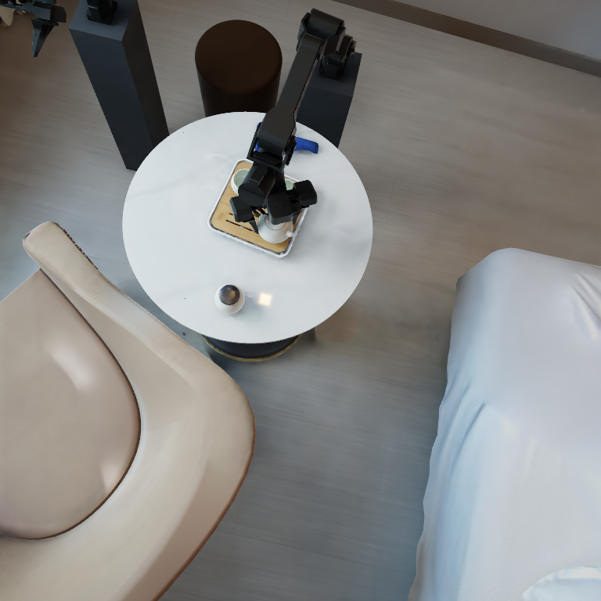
the white teapot at (278, 237) vs pixel (302, 95) depth delta: 0.2 m.
pixel (2, 199) distance from lens: 2.1 m.
Euclidean distance pixel (566, 111) to pixel (23, 96): 2.2 m.
distance between the white teapot at (278, 237) and pixel (302, 95): 0.3 m.
